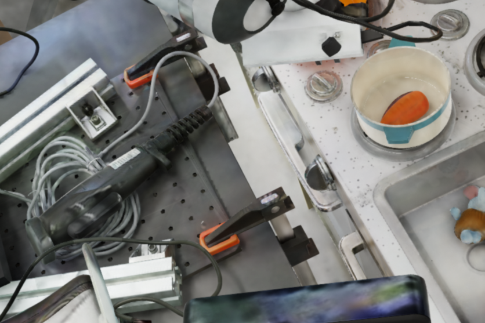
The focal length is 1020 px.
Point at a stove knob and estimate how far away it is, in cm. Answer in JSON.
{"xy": [321, 86], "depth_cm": 138.5}
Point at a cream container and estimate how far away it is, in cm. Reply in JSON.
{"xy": [399, 77], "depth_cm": 134.3}
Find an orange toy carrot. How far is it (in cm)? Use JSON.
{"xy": [406, 111], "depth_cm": 129.2}
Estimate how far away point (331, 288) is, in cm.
69.9
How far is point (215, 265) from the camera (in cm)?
103.2
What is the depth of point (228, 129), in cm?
139.5
